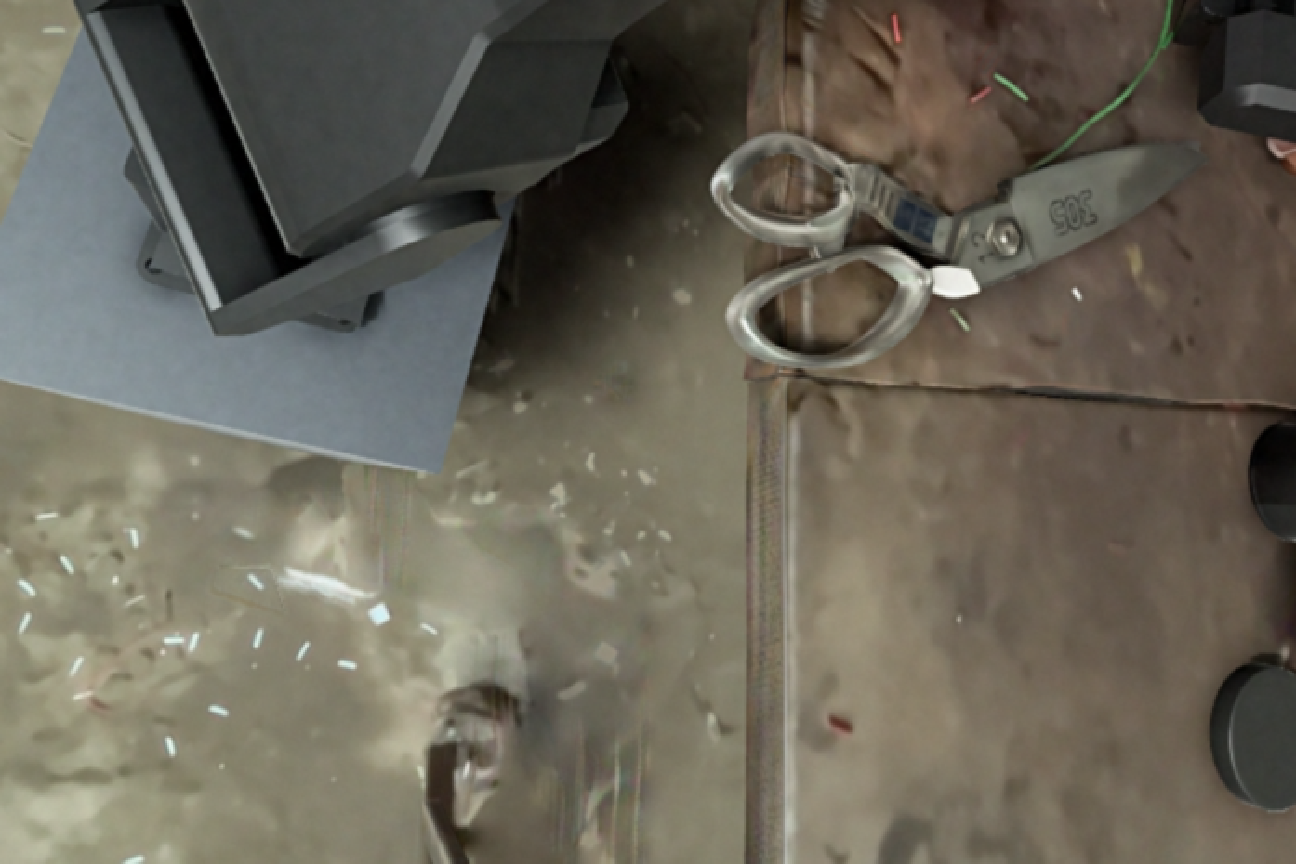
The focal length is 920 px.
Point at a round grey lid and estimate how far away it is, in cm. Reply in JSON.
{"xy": [1261, 762], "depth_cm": 42.1}
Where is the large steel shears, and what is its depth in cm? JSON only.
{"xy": [1006, 235], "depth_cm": 39.6}
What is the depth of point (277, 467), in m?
1.07
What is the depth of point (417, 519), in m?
1.12
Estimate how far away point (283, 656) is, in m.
1.03
